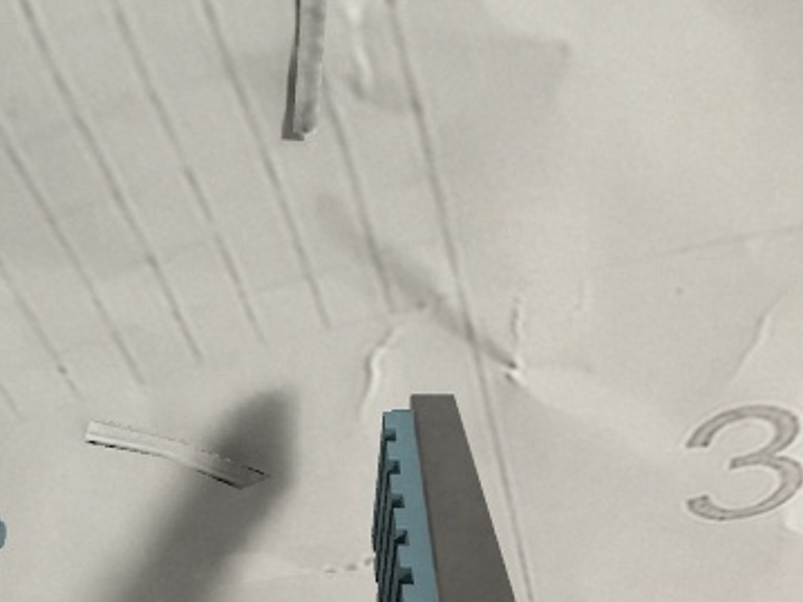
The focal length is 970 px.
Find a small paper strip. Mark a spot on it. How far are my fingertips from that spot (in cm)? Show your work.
Where the fingertips would meet: at (185, 474), depth: about 11.1 cm
Small paper strip: at (177, 448), depth: about 15.3 cm
Ahead = object depth - fingertip depth = 15.3 - 11.1 = 4.2 cm
Right of the fingertips: about -0.6 cm
Down from the fingertips: about 0.3 cm
Total distance = sqrt(ahead^2 + right^2 + down^2) = sqrt(4.2^2 + (-0.6)^2 + 0.3^2) = 4.3 cm
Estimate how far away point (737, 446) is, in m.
0.158
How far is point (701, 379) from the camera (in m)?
0.148
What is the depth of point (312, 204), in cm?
12.8
